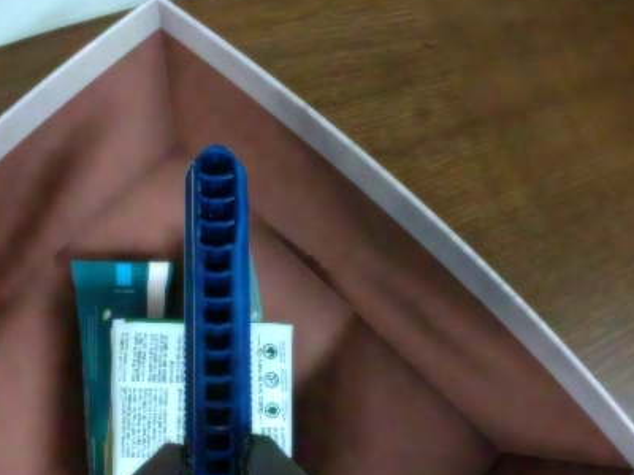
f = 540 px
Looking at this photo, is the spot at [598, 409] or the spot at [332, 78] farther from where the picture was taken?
the spot at [332, 78]
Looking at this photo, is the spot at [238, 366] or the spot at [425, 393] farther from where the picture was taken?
the spot at [425, 393]
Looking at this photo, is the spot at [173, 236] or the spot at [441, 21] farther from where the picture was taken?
the spot at [441, 21]
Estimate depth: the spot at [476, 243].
229 mm
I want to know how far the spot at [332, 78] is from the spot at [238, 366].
180 mm
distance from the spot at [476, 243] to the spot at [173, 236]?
127 mm
